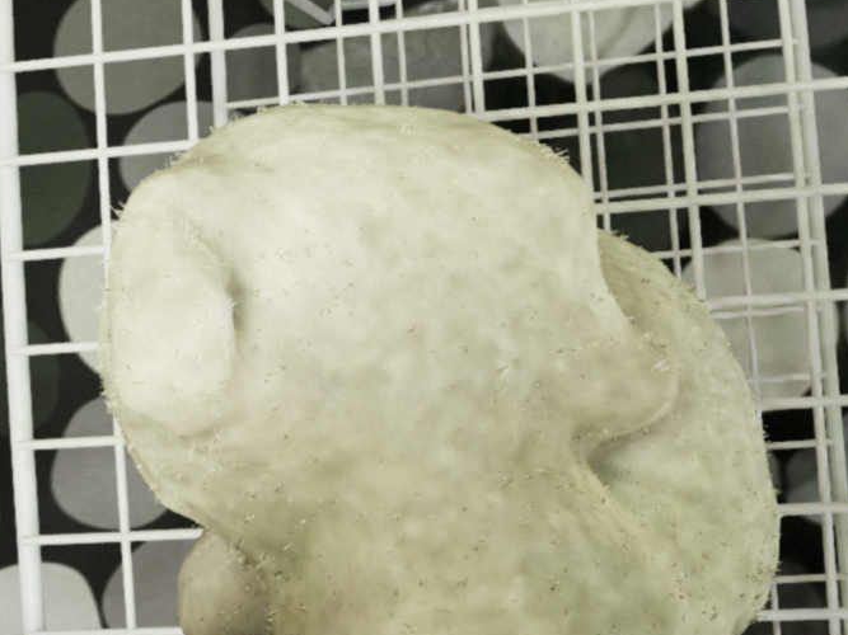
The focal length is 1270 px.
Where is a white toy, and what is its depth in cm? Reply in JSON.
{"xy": [505, 525], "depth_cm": 16.0}
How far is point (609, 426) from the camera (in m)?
0.177
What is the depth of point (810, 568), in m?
0.664
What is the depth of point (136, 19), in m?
0.743
